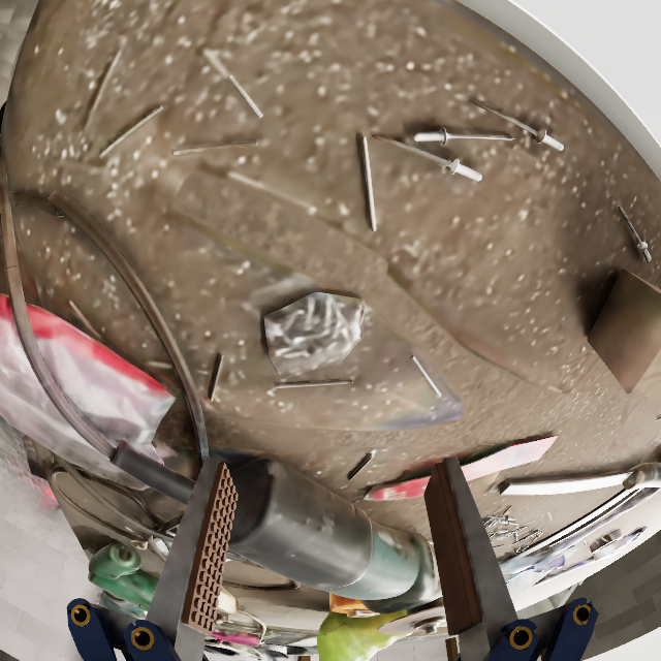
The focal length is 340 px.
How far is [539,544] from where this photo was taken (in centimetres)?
31.2

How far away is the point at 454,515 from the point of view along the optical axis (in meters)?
0.083

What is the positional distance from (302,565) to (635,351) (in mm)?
207

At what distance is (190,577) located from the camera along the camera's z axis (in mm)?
66

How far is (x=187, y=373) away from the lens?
15.3cm

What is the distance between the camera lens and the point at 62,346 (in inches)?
4.62

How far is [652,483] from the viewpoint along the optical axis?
21.6 centimetres

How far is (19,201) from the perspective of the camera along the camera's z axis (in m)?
0.100

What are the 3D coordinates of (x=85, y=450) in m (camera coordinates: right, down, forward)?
(-0.142, 0.070, 0.154)

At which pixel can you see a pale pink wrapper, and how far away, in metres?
(522, 455), 0.197 metres

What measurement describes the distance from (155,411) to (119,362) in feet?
0.103

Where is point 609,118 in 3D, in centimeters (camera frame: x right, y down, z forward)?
(11.5, -8.7, 8.8)

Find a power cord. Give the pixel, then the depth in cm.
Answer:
(161, 328), 13.7 cm

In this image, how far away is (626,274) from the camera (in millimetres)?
122

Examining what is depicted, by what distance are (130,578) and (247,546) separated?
0.394 m

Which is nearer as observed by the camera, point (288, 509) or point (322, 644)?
point (288, 509)

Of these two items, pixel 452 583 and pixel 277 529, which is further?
pixel 277 529

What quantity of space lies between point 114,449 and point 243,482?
81 mm

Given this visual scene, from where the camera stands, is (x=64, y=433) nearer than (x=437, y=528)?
No
